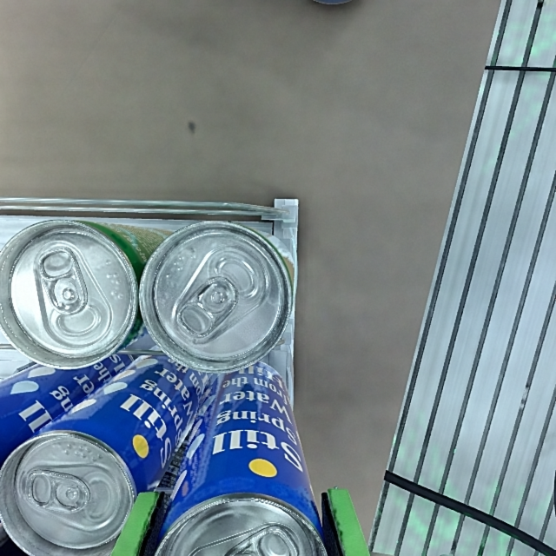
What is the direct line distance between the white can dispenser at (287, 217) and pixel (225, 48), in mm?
Looks like 133 mm.
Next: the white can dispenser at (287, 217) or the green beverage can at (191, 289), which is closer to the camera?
The green beverage can sits closer.
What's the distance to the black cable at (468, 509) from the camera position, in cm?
It's 37.4 cm away.
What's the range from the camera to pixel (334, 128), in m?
Roughly 0.262 m.
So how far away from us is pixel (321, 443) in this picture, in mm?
It's roughly 283 mm from the lens.
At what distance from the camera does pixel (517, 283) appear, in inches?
Its depth is about 15.8 in.
